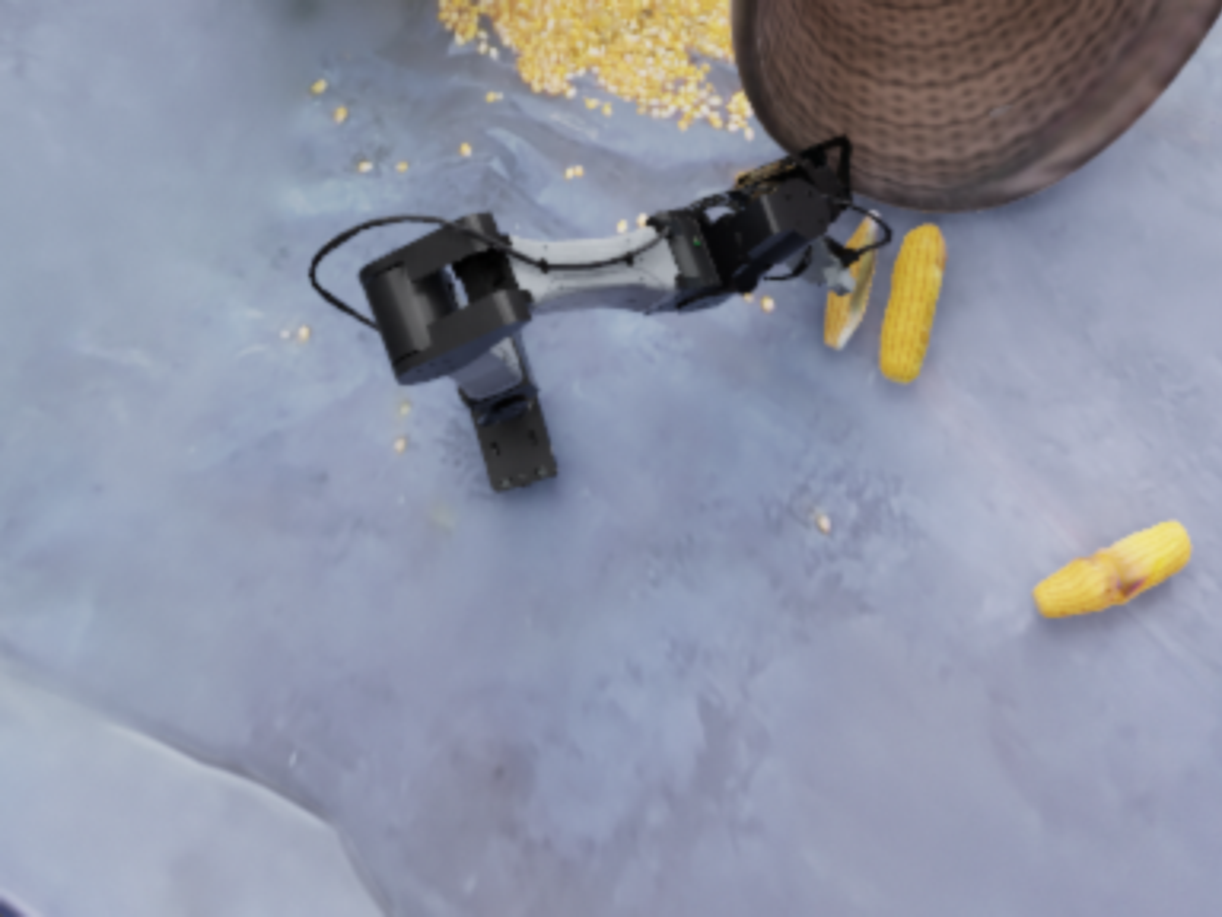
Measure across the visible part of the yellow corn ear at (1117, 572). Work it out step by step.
Real span ≈ 16.5 cm
Opposite edges: (1037, 607), (1189, 542)
Span in the image = √((1189 - 1037)² + (607 - 542)²) = 165 px
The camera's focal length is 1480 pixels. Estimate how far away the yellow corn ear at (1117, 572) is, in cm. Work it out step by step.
Distance from the camera = focal length × real span / span in the image = 1480 × 16.5 / 165 = 148.0 cm
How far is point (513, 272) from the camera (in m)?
1.133
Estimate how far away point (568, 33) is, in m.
1.582
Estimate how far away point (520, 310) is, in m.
1.120
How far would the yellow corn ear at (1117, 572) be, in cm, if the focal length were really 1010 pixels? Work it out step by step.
Distance from the camera = focal length × real span / span in the image = 1010 × 16.5 / 165 = 101.0 cm
